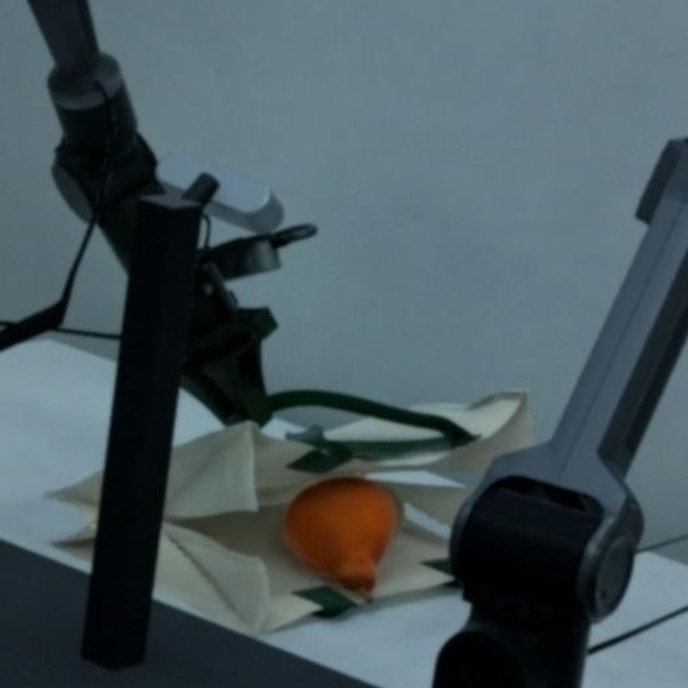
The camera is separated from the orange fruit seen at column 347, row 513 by nine feet.
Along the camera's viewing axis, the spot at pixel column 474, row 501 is seven feet out.
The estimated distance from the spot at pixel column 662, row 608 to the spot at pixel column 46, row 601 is two feet.
